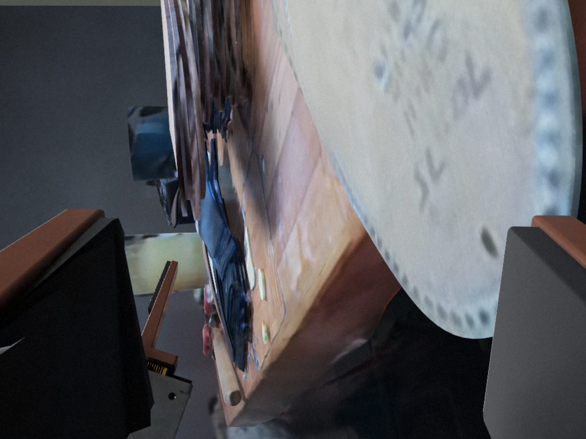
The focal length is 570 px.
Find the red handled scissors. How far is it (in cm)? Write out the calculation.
Pixel: (207, 342)
Edges: (205, 355), (208, 284)
Apparent size = sqrt((208 - 205)**2 + (355 - 284)**2) = 71 px
Physical size ~ 11.6 cm
Depth = focal length * physical size / apparent size = 570 * 11.6 / 71 = 93.1 cm
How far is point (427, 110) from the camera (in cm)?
15.9
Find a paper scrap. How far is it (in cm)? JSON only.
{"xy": [252, 278], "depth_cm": 54.5}
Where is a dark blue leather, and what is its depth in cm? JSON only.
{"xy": [224, 231], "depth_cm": 57.7}
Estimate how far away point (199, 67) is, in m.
0.443
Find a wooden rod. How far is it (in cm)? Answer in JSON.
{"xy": [225, 371], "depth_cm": 78.7}
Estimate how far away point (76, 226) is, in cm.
5.8
